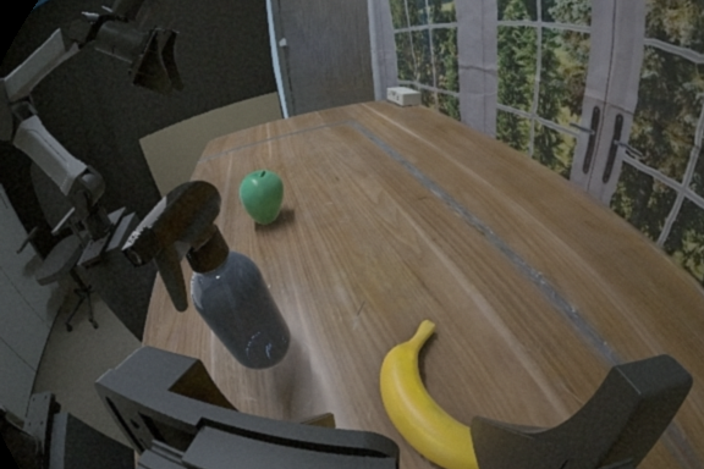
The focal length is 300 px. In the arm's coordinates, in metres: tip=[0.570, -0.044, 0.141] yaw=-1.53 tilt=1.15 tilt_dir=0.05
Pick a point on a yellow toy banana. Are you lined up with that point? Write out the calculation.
Yellow toy banana: at (425, 437)
Where the gripper would land if it went straight down: (404, 450)
Offset right in the picture ≈ 0.015 m
Offset up in the picture ≈ 0.003 m
Picture right, in the arm's axes = (cos(yaw), sin(yaw)) = (cos(-1.53), sin(-1.53)) = (0.041, -0.999)
Picture up, in the arm's axes = (-sin(yaw), cos(yaw)) = (0.999, 0.041)
Move = offset right · picture right + offset up · picture up = 0.015 · (0.041, -0.999) + 0.003 · (0.999, 0.041) = (0.004, -0.015) m
Goal = tip + move = (0.570, -0.044) + (0.004, -0.015) = (0.574, -0.059) m
Distance to move = √(0.004² + (-0.015)²) = 0.016 m
Lined up (within 0.02 m)? 0.016 < 0.02, so yes
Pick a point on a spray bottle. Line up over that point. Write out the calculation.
Spray bottle: at (254, 347)
Where the gripper would land if it went straight down: (404, 450)
Offset right in the picture ≈ -0.121 m
Offset up in the picture ≈ 0.061 m
Picture right, in the arm's axes = (cos(yaw), sin(yaw)) = (cos(-1.53), sin(-1.53)) = (0.041, -0.999)
Picture up, in the arm's axes = (-sin(yaw), cos(yaw)) = (0.999, 0.041)
Move = offset right · picture right + offset up · picture up = -0.121 · (0.041, -0.999) + 0.061 · (0.999, 0.041) = (0.056, 0.123) m
Goal = tip + move = (0.570, -0.044) + (0.056, 0.123) = (0.626, 0.079) m
Distance to move = √(0.056² + 0.123²) = 0.135 m
Lined up before moving (within 0.02 m)? 0.135 ≥ 0.02, so no
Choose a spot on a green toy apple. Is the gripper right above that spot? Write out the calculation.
Green toy apple: at (257, 199)
Where the gripper would land if it went straight down: (404, 450)
Offset right in the picture ≈ -0.207 m
Offset up in the picture ≈ 0.282 m
Picture right, in the arm's axes = (cos(yaw), sin(yaw)) = (cos(-1.53), sin(-1.53)) = (0.041, -0.999)
Picture up, in the arm's axes = (-sin(yaw), cos(yaw)) = (0.999, 0.041)
Move = offset right · picture right + offset up · picture up = -0.207 · (0.041, -0.999) + 0.282 · (0.999, 0.041) = (0.273, 0.218) m
Goal = tip + move = (0.570, -0.044) + (0.273, 0.218) = (0.843, 0.174) m
Distance to move = √(0.273² + 0.218²) = 0.349 m
Lined up (within 0.02 m)? 0.349 ≥ 0.02, so no
